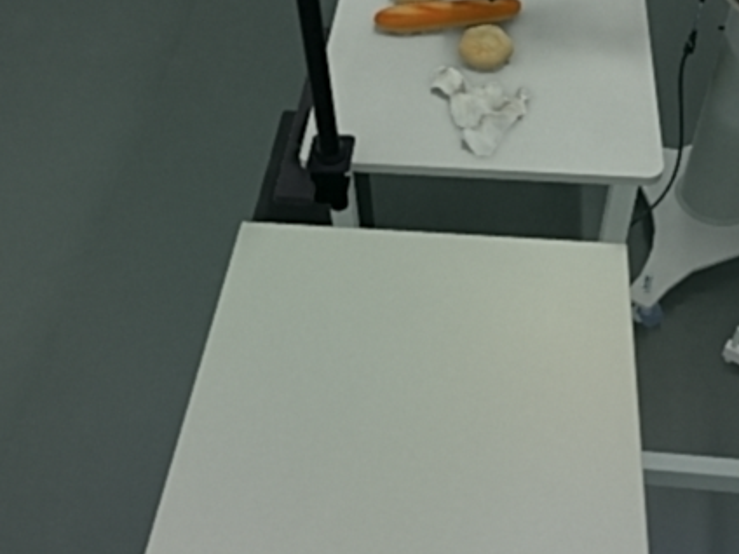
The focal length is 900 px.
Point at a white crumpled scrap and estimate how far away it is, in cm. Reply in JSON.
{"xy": [483, 119], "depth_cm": 153.9}
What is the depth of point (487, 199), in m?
2.431
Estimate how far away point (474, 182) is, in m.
2.475
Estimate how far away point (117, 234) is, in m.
2.419
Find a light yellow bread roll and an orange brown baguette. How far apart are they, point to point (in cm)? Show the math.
Light yellow bread roll: at (481, 51), depth: about 162.8 cm
Orange brown baguette: at (485, 9), depth: about 171.4 cm
Offset in the image plane: about 9.4 cm
Depth offset = 171.4 - 162.8 = 8.6 cm
Distance = sqrt(offset in the image plane^2 + depth offset^2) = sqrt(9.4^2 + 8.6^2) = 12.7 cm
